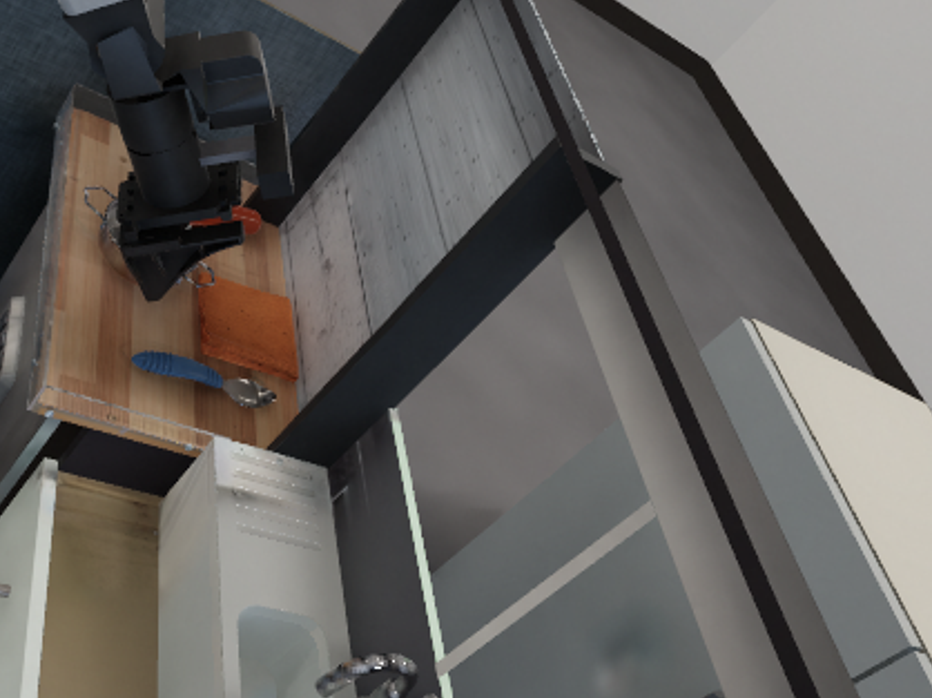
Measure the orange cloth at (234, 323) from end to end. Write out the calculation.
Real span ≈ 9.6 cm
Endpoints: (200, 313), (293, 341)
Span in the image = √((293 - 200)² + (341 - 313)²) = 97 px
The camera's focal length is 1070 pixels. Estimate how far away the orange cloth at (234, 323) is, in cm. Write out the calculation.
Distance from the camera = focal length · real span / span in the image = 1070 · 9.6 / 97 = 105.9 cm
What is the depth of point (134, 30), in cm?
75.2
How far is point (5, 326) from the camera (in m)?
1.021
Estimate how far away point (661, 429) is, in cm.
63.6
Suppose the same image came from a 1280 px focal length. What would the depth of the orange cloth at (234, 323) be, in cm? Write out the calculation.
Distance from the camera = focal length · real span / span in the image = 1280 · 9.6 / 97 = 126.7 cm
